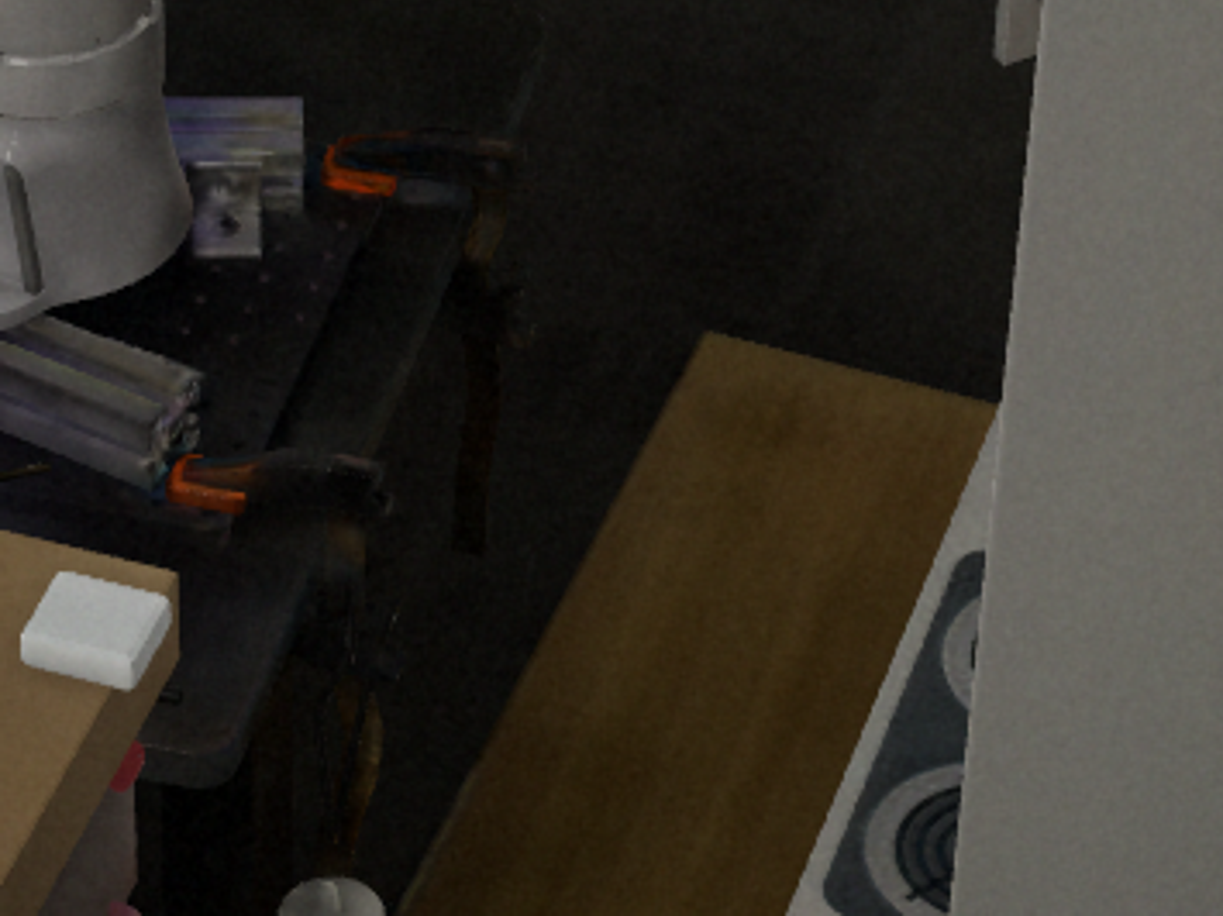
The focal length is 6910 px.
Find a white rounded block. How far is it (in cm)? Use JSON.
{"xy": [91, 614], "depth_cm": 247.5}
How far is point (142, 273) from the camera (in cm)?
340.9
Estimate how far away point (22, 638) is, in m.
2.467
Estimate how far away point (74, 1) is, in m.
3.301
